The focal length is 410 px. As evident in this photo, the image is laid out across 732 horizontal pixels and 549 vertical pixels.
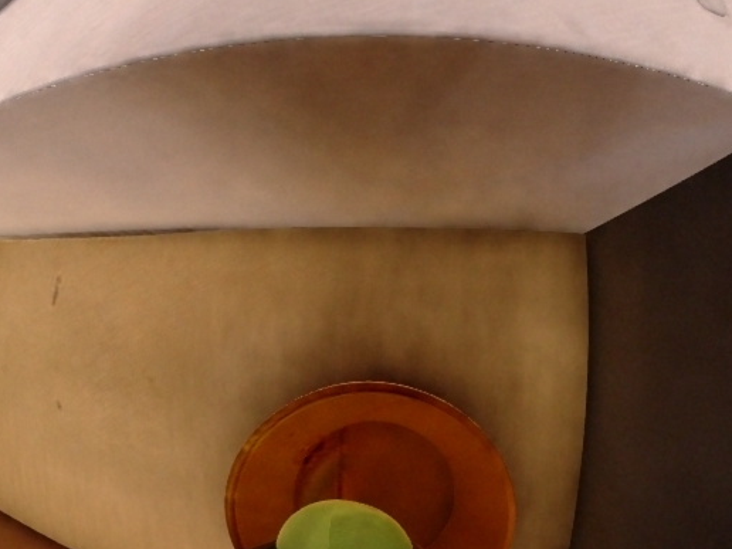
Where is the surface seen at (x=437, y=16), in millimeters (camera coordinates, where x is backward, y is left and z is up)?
(-39, -8, 29)

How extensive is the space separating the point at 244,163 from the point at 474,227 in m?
0.077

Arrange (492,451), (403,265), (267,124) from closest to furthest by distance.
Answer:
(267,124)
(492,451)
(403,265)

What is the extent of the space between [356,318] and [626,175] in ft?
0.290

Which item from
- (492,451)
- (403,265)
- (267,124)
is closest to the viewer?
(267,124)

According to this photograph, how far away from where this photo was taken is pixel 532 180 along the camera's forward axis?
0.082 metres

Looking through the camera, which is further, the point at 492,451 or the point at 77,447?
the point at 77,447

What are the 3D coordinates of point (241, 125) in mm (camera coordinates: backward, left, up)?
(-63, 21, 25)

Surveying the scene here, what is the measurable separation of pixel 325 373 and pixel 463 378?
0.044 m

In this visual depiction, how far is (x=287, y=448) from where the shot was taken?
112mm

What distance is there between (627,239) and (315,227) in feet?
0.319

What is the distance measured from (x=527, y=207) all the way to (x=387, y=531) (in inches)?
3.45

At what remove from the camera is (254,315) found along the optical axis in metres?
0.133

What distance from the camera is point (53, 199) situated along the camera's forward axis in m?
0.101

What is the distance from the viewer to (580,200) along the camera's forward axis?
9.1 cm

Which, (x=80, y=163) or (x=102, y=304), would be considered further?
(x=102, y=304)

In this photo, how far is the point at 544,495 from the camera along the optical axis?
0.112 metres

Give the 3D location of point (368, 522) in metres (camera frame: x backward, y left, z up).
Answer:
(-0.079, 0.000, -0.055)

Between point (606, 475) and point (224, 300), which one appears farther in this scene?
point (224, 300)

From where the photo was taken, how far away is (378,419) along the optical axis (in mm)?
117

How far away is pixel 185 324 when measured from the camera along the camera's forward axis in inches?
5.33

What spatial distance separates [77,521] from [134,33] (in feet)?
0.620

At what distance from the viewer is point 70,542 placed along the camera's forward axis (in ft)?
0.403
